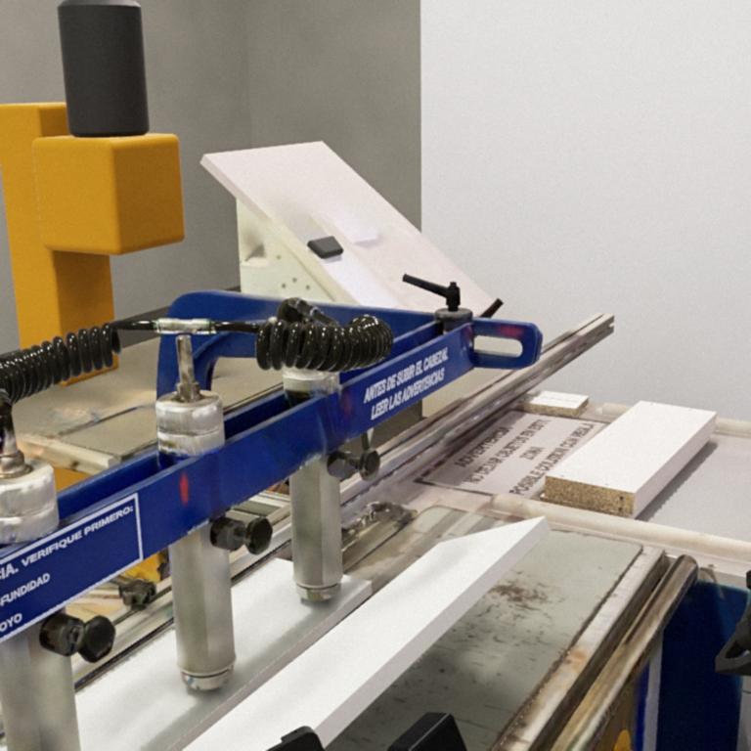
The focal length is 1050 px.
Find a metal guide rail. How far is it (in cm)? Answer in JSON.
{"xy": [405, 445], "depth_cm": 152.3}
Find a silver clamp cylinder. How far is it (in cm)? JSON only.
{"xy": [312, 526], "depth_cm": 108.6}
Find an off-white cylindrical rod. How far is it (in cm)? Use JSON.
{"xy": [601, 523], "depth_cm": 139.4}
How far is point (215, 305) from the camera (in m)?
1.55
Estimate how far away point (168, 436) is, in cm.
88.6
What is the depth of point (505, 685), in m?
1.00
